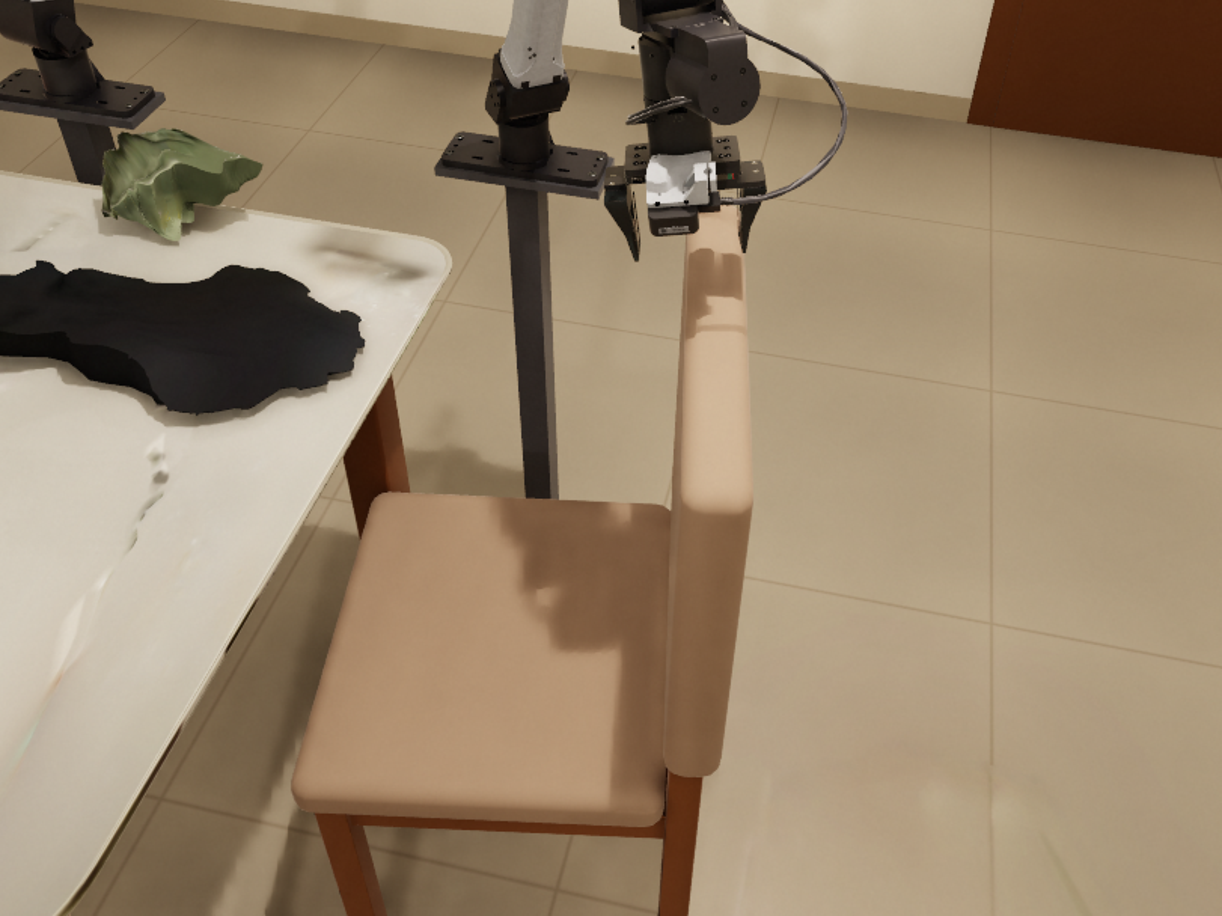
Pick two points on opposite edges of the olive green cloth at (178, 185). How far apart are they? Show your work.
True span ≈ 15.4 cm
Edge pixels: (104, 159), (222, 201)
Span in the image = √((222 − 104)² + (201 − 159)²) = 125 px
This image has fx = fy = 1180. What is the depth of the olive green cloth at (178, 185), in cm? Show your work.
Distance = focal length × true span / span in the image = 1180 × 15.4 / 125 = 145.4 cm
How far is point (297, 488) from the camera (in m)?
1.143
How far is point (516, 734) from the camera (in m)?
1.290
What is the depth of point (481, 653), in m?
1.367
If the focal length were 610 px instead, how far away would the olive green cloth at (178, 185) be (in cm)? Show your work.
Distance = focal length × true span / span in the image = 610 × 15.4 / 125 = 75.2 cm
